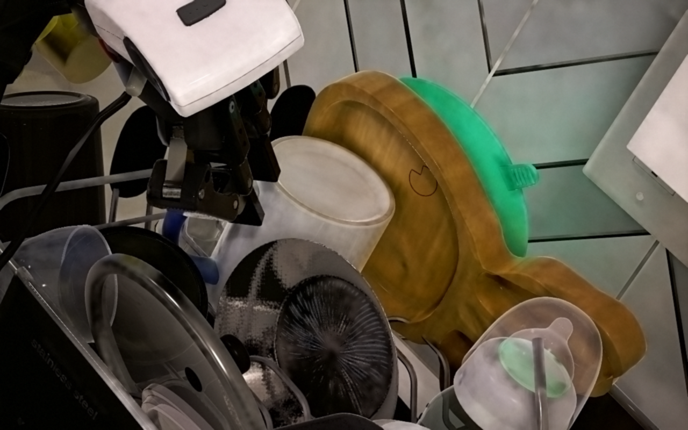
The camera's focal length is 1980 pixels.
Prompt: Is it the surface at (x=590, y=69) or the surface at (x=237, y=405) that's farther from the camera?
Response: The surface at (x=590, y=69)

Prompt: how far away is the surface at (x=470, y=9) from the camera in this shot
Response: 1238 mm

Prompt: From the viewpoint of this shot, is the surface at (x=409, y=69) under 700 mm away? Reply YES or NO.
Response: NO

Prompt: When you look at this picture and think about how far things are from the camera, which would you say is nearer, the surface at (x=556, y=143) or the surface at (x=633, y=342)?
Response: The surface at (x=633, y=342)

Prompt: Roughly how far is the surface at (x=470, y=9) from the surface at (x=237, y=405) in the actual scene?
Response: 405 mm

